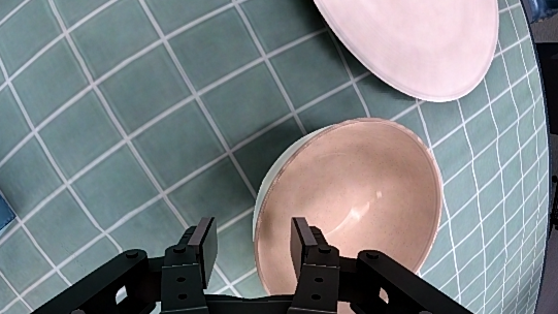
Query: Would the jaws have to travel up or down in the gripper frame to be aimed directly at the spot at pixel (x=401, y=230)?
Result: Down.
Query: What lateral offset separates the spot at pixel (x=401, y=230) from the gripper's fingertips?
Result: Right 99 millimeters.
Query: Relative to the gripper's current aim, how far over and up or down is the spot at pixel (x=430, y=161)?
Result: Right 99 millimeters, up 40 millimeters.
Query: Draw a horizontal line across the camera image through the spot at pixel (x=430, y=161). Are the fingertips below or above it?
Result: Below.
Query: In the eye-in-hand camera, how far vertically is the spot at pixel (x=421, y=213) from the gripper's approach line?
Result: Up 4 millimeters.
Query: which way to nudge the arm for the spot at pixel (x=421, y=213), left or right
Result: Right.
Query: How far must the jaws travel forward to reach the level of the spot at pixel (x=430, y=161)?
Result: 6 millimeters.
